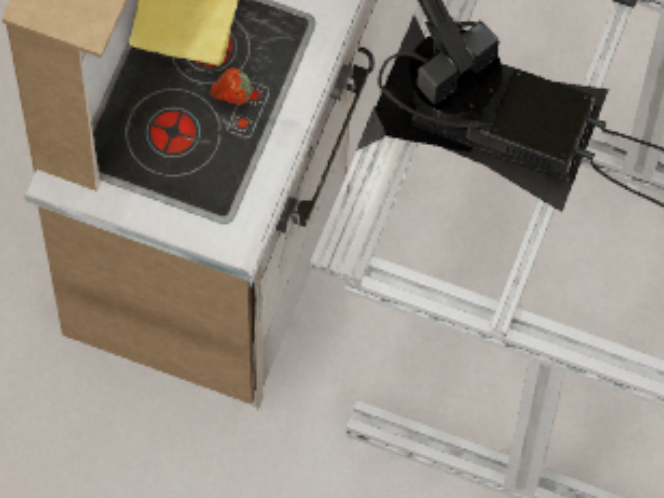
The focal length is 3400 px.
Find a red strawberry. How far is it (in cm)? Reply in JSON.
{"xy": [238, 87], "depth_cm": 384.8}
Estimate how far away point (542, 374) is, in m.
3.859
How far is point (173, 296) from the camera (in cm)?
403.2
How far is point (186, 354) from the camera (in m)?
4.218
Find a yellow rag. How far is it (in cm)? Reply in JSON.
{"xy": [186, 3], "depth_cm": 392.0}
